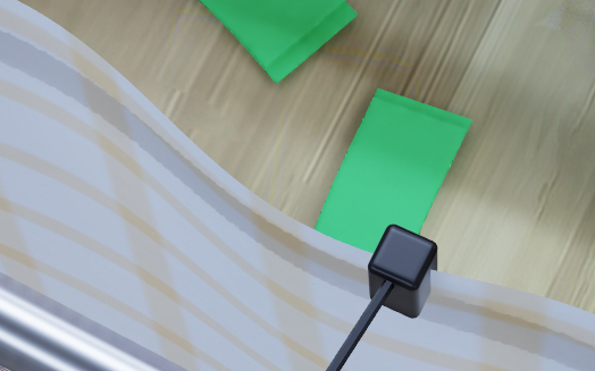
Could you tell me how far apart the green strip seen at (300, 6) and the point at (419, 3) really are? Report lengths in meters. 0.06 m.
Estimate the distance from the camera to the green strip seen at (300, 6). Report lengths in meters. 1.65 m.
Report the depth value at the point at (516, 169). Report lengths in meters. 1.61 m.
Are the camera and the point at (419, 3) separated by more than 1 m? Yes.
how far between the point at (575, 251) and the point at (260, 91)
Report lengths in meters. 0.19 m.
